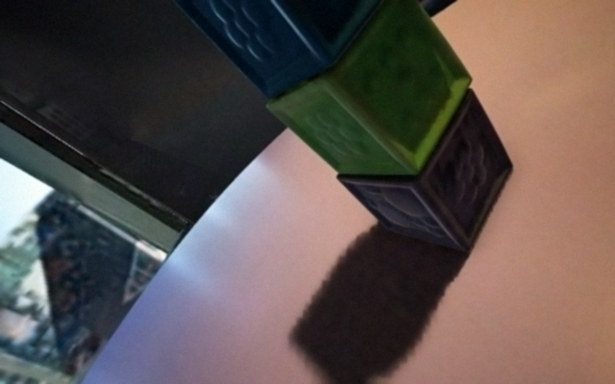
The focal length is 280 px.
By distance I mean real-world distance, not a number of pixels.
How much distance lies between the point at <591, 350> and the point at <384, 270>, point to point? Reply in plain English.
Straight line: 8.7 cm.
Along the viewing direction, how far away is the grey block at <444, 214>? Reply in plain English.
I'd estimate 12.3 cm.
How far does the camera sit from the point at <591, 350>? Reply in plain English.
Somewhere near 8.9 cm.
How far do you reckon the point at <116, 333> is from the grey block at <444, 214>? Reply in plain English.
Roughly 53.0 cm in a straight line.
Note to self: check how much farther the point at <384, 270> is from the camera than the point at <354, 133>. Reply in plain English.
About 5.1 cm further away.
